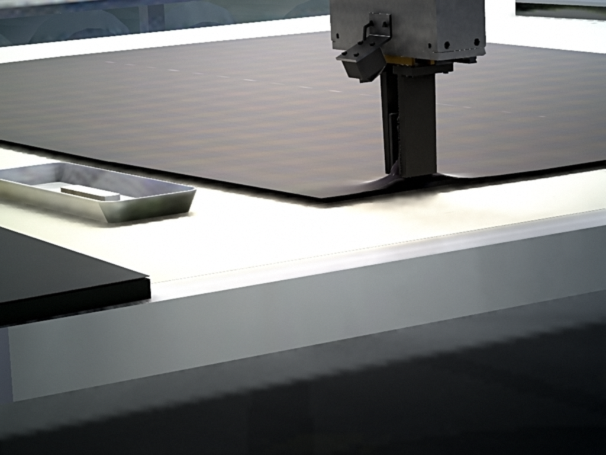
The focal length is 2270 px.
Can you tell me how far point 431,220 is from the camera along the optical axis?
1603 millimetres

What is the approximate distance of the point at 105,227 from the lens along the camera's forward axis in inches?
64.68

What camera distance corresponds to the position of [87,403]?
286.6 centimetres

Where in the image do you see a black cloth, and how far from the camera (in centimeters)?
(60, 268), 141.3 centimeters

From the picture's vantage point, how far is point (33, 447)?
266.6cm

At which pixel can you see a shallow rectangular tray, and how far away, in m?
(168,195), 1.668 m

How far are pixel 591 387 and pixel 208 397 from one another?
481mm

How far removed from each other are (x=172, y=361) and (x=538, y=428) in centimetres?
132.2

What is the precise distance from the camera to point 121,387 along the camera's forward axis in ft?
9.652

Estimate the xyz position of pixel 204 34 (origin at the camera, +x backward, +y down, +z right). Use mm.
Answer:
(-3245, -277, -141)

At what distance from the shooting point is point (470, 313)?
1.499 meters

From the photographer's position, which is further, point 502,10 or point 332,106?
point 502,10

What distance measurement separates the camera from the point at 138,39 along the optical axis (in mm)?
3200

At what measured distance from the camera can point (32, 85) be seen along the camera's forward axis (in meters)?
2.584

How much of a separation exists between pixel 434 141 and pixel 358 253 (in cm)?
24.7

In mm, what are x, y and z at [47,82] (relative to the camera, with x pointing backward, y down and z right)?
(-2616, -168, -295)

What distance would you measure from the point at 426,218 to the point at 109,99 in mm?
855

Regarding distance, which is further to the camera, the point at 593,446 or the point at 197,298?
the point at 593,446

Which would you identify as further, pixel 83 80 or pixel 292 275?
pixel 83 80
